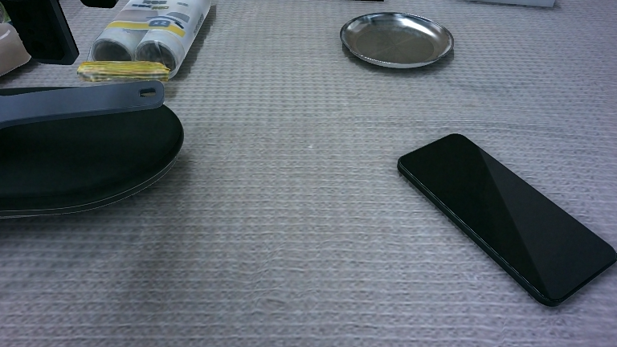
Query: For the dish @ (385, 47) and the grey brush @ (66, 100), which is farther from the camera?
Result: The dish
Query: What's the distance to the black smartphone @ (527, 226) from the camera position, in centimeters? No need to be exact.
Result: 30 cm
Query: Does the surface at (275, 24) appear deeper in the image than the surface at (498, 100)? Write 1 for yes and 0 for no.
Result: 1
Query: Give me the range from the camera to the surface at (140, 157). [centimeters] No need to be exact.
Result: 31 cm
